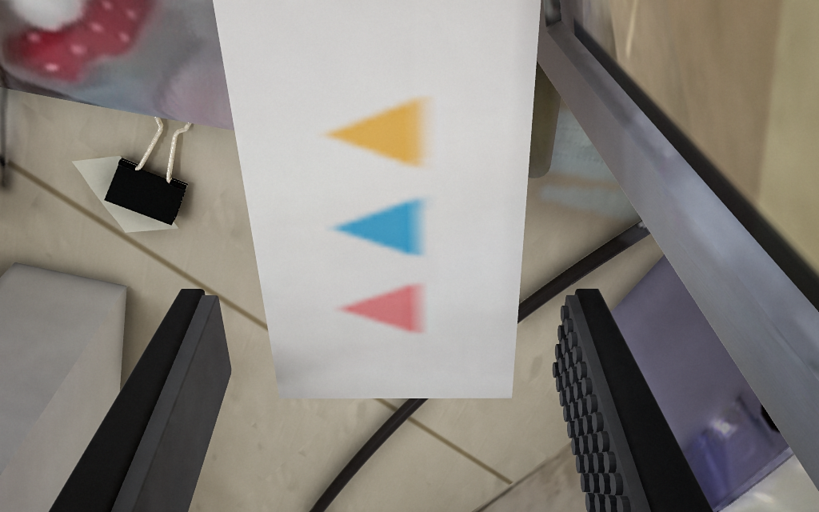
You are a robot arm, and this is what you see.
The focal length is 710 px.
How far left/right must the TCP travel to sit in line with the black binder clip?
From here, 9.3cm to the left.
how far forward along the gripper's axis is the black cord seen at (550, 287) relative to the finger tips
11.3cm along the approach axis.
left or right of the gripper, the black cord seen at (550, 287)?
That's right.
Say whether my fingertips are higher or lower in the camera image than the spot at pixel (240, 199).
In the camera image, the fingertips appear lower than the spot at pixel (240, 199).
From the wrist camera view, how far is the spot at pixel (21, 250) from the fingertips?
It's 20.3cm.
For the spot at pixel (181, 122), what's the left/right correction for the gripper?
Around 7.8cm to the left.
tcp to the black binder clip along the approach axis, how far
Roughly 11.0cm ahead of the tips.
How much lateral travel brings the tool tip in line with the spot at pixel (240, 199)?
Something like 6.1cm to the left.
